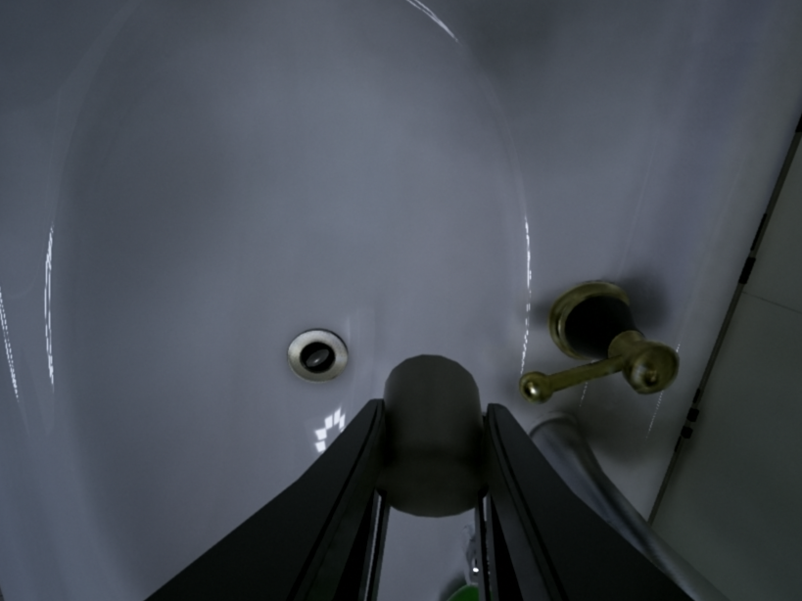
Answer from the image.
**How far apart sideways are the gripper tips and the sink drain stopper, and in what direction?
(A) 4.9 inches left (B) 4.9 inches right**
A

**What's the forward offset of the sink drain stopper from the fingertips along the tool axis?
(A) 11.5 inches (B) 6.1 inches**
A

